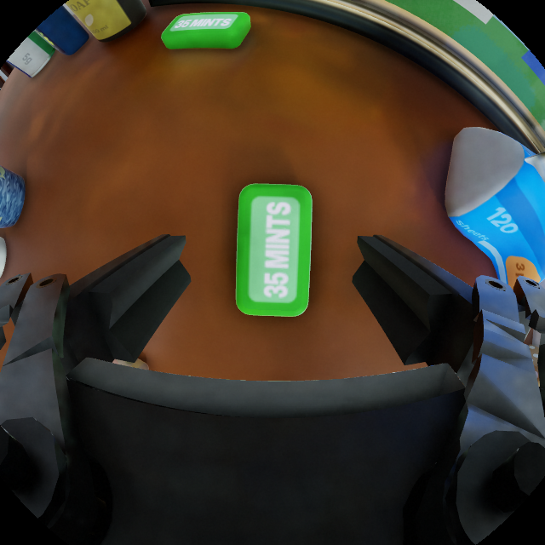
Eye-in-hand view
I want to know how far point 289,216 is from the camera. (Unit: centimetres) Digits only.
13.4
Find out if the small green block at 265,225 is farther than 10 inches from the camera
No.
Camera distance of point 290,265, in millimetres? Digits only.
136
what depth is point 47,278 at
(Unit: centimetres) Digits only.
3.8
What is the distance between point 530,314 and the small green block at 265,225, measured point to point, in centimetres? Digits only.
12.7
